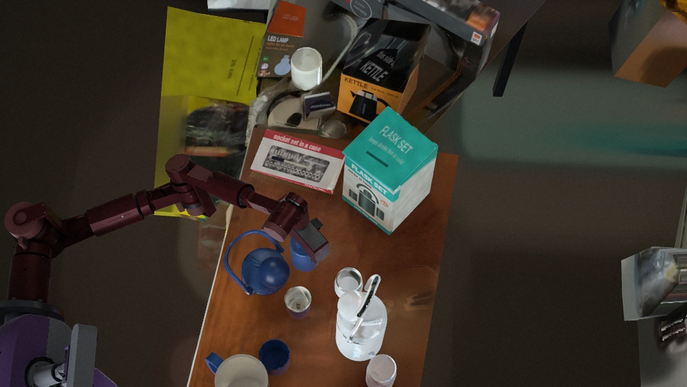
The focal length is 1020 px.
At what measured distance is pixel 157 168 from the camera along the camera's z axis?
10.349 feet

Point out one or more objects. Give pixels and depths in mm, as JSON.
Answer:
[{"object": "teal flask box", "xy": [391, 189], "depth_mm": 2538}, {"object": "beige black disc", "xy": [288, 106], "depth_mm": 2952}, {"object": "small grey disc", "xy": [339, 127], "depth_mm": 2930}, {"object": "orange kettle box", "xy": [390, 65], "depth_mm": 2805}]

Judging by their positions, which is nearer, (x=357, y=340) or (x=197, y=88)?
(x=357, y=340)

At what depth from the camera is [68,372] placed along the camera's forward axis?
6.903 ft

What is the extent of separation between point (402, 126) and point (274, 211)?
51.7cm

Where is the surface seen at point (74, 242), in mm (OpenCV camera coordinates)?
(-664, 121, 2502)

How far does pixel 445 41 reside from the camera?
292.9cm

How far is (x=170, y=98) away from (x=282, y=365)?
107.4 cm

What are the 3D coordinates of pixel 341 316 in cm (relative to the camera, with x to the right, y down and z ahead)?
(-0.4, 29.8, 246.0)

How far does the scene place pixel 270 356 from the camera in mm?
2599

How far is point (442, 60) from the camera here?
302.3 centimetres

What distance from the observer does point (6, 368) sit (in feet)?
7.129

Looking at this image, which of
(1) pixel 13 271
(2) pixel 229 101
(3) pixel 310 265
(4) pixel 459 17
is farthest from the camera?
(2) pixel 229 101

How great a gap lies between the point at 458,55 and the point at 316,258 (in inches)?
34.40

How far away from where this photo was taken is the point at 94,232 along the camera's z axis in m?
2.473

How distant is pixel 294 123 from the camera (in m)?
2.931

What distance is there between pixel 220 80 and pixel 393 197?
0.969 m

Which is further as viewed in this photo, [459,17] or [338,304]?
[459,17]
